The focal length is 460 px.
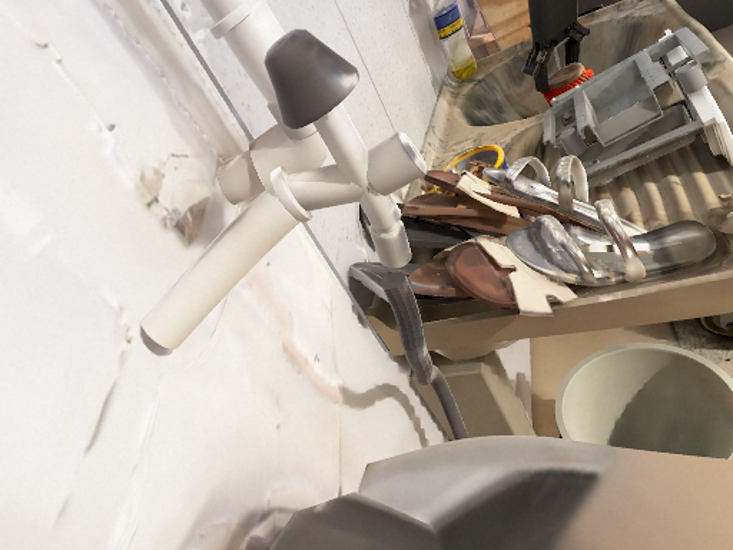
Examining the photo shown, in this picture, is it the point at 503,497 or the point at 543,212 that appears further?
the point at 543,212

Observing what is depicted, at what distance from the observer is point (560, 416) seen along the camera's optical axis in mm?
990

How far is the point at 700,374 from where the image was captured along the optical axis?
0.946 metres

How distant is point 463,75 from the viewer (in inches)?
47.53

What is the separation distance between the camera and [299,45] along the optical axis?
23.8 cm

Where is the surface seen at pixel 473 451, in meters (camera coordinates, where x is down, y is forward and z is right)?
(0.102, 0.266, 0.062)

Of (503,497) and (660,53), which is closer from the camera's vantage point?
(503,497)

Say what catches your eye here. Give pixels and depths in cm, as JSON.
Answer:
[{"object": "detergent bottle", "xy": [461, 53], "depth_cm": 118.2}, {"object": "grey drawer insert", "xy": [604, 99], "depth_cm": 72.7}, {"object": "dark grey hose", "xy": [417, 358], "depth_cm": 37.3}, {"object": "silver sandal", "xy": [530, 188], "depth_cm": 63.9}, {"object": "brown sandal", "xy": [478, 274], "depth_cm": 49.9}]

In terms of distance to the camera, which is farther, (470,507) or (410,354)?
(410,354)

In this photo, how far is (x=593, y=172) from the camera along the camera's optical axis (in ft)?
2.104

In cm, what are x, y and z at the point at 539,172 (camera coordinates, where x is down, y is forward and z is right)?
(-14.9, 66.8, 25.0)

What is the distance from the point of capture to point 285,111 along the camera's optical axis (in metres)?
0.252

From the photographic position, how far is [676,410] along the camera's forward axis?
3.438ft

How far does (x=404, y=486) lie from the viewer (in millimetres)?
270

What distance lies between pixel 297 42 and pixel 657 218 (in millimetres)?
541

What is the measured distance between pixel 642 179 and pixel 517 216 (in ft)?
0.697

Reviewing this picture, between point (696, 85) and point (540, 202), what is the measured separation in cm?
24.3

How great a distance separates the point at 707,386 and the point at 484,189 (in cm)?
71.5
